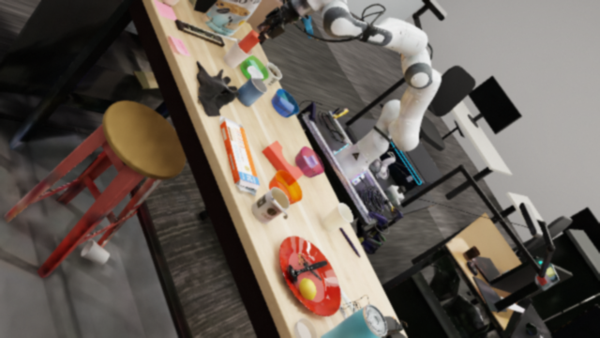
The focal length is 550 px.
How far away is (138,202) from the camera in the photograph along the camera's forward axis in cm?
216.1

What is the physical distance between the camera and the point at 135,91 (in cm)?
293.5

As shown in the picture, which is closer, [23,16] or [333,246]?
[333,246]

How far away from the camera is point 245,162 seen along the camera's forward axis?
169.7cm

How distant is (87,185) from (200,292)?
74.1cm

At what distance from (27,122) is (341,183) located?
1.36 m

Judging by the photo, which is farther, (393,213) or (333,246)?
(393,213)

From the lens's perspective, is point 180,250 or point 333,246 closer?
point 333,246

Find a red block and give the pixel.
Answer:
(248, 40)

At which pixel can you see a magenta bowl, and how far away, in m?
[301,163], 1.969 m

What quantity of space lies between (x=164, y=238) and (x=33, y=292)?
723 millimetres

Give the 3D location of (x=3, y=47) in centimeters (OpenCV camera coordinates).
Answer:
(-146.7, -60.0, 272.9)

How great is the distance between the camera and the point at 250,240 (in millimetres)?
1545

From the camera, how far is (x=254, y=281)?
1.53 m

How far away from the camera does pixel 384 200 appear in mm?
2594

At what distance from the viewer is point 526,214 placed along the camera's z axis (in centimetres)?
225.0

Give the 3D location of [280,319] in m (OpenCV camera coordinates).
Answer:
(-0.051, 0.398, 1.460)

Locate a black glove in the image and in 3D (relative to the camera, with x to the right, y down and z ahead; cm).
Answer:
(216, 102), at (-27.5, -21.6, 180.7)

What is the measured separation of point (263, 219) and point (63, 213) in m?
1.22

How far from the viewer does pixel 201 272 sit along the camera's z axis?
2.73 metres
